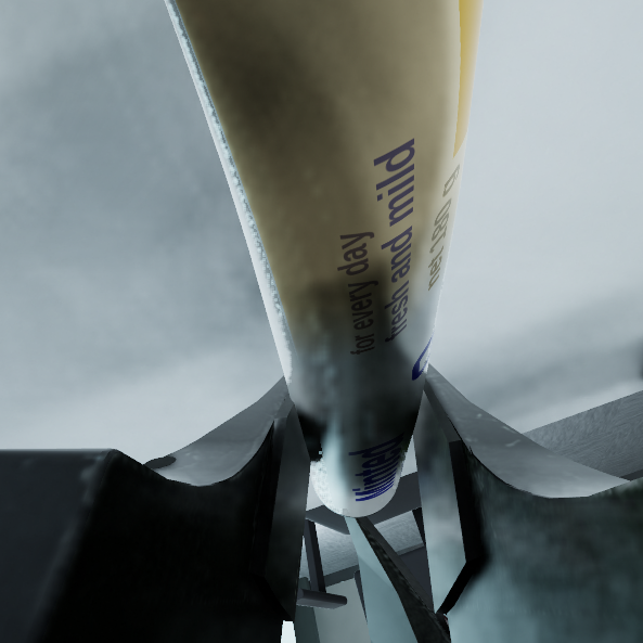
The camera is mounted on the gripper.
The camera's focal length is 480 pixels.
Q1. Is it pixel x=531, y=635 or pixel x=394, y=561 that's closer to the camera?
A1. Pixel x=531, y=635

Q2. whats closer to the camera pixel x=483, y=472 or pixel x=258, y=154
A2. Pixel x=258, y=154

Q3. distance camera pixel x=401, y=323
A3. 7 cm

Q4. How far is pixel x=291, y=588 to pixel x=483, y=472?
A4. 6 cm

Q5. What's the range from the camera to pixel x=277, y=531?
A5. 9 cm

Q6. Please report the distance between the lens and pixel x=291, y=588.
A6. 11 cm

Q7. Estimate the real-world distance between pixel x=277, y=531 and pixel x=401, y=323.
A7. 5 cm

